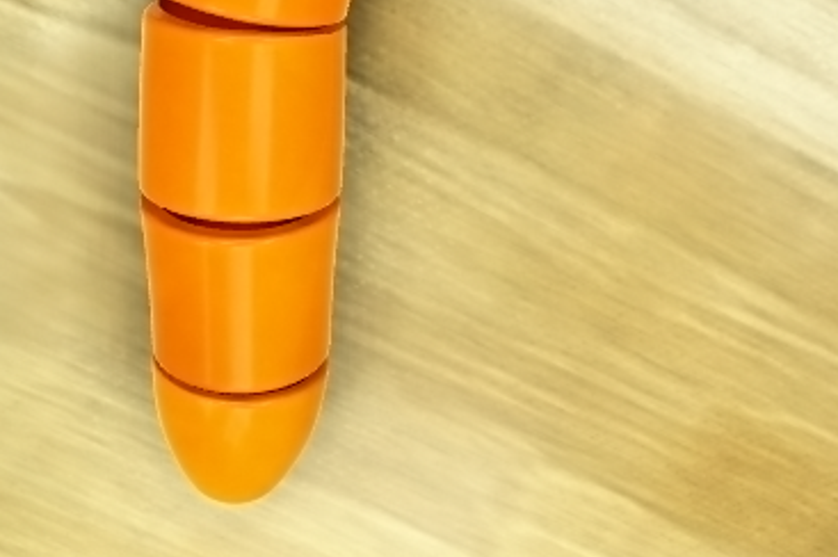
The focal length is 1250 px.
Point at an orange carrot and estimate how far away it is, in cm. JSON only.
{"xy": [229, 90], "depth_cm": 19.5}
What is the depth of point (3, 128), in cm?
23.3
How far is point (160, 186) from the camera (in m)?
0.205
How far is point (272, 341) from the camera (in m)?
0.212
